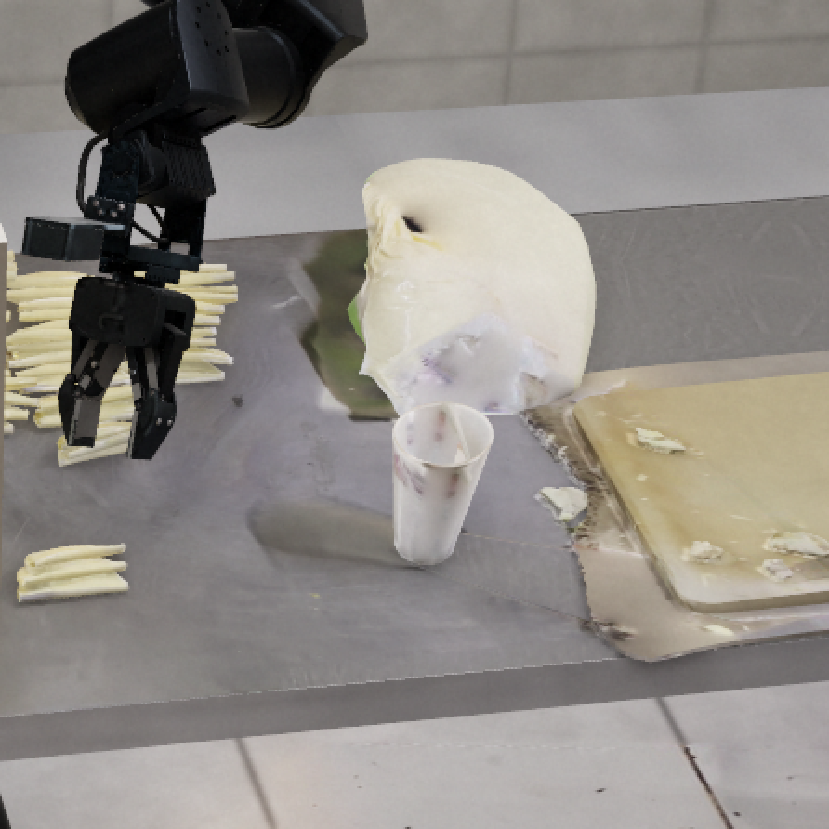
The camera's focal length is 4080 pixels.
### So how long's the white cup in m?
0.12

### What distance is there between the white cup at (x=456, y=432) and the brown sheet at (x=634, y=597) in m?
0.19

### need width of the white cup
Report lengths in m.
0.06

